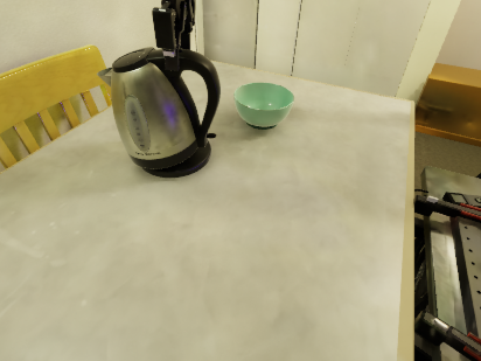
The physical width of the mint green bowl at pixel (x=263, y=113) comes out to 13.3 centimetres.
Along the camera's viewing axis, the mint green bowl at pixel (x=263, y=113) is 71.5 centimetres out.
